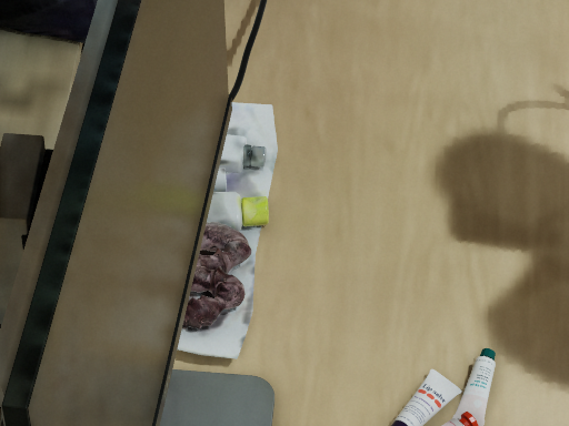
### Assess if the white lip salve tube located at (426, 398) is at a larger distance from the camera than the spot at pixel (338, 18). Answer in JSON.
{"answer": false}

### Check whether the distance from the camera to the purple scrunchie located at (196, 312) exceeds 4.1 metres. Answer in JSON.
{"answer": false}

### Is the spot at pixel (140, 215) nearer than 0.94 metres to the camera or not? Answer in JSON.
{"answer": false}

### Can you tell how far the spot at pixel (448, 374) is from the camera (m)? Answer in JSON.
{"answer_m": 1.77}

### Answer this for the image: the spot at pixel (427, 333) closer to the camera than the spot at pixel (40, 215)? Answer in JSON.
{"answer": false}

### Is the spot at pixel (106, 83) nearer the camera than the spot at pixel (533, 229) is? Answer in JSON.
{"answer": true}

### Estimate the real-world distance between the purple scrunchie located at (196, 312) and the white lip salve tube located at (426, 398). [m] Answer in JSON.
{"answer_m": 0.19}

